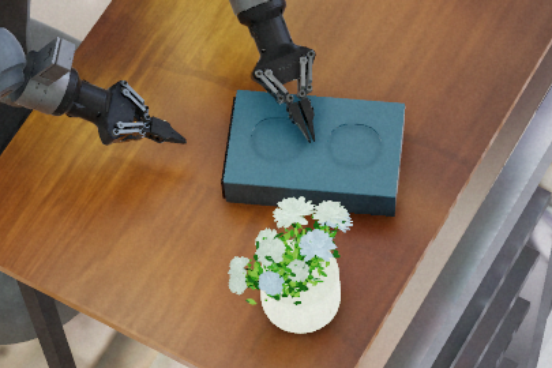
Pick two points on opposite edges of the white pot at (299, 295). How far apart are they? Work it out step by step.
Real size ~ 18.0 cm
Edges: (277, 325), (298, 197)
Size in the image = sqrt((298 - 277)**2 + (325 - 197)**2) = 130 px
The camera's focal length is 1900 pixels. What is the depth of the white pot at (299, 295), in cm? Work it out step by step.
Distance from the camera = focal length * real size / size in the image = 1900 * 18.0 / 130 = 263.1 cm
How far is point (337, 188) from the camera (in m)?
2.581
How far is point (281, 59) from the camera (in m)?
2.591
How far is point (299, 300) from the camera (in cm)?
250.0
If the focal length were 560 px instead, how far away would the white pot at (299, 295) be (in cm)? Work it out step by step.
Distance from the camera = focal length * real size / size in the image = 560 * 18.0 / 130 = 77.5 cm
